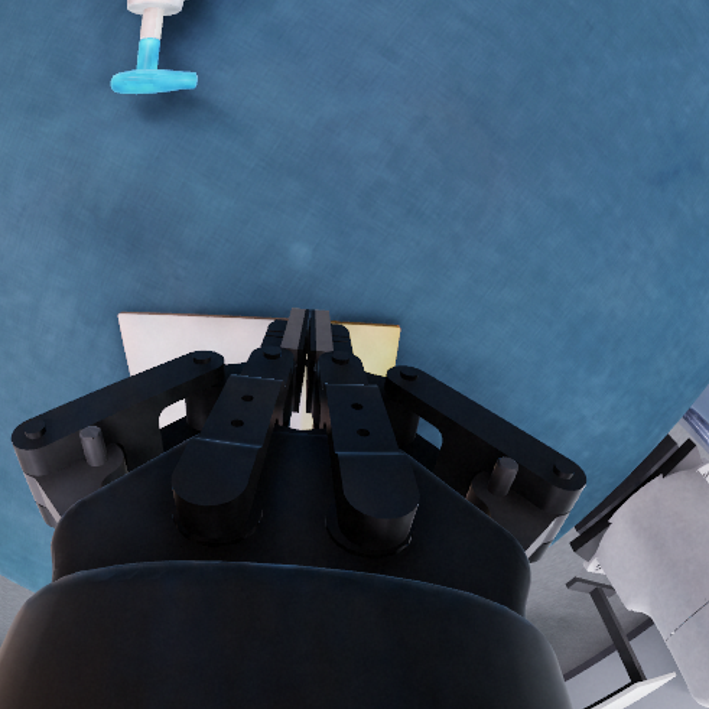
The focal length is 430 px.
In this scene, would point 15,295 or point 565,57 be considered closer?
point 565,57

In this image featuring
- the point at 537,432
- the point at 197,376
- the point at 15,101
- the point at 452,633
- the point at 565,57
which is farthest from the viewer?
the point at 537,432

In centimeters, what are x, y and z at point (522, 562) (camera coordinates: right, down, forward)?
(2.9, 3.5, 6.3)

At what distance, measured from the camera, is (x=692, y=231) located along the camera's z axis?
0.792 ft

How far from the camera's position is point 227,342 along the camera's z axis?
234mm

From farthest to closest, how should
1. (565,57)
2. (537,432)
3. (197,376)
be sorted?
(537,432), (565,57), (197,376)

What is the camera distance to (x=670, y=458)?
356mm

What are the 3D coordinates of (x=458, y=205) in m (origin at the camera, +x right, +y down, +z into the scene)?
(0.057, -0.080, 0.219)

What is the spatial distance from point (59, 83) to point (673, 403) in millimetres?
506

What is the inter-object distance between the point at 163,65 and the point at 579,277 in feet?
0.875

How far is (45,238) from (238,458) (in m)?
0.216

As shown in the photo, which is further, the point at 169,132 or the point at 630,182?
the point at 630,182

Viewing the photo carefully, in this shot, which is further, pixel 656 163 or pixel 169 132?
pixel 656 163

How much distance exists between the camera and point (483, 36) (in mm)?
176

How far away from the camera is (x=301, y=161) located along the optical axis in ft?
0.651

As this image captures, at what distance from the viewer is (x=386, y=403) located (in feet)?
0.370

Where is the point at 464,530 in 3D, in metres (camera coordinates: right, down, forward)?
(0.019, 0.030, 0.068)

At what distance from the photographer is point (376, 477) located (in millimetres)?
67

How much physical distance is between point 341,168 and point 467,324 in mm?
116

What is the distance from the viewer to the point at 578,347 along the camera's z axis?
0.273 meters

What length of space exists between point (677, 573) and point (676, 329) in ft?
0.734

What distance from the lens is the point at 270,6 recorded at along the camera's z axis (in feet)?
0.519

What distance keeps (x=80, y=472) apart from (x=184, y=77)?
159 millimetres
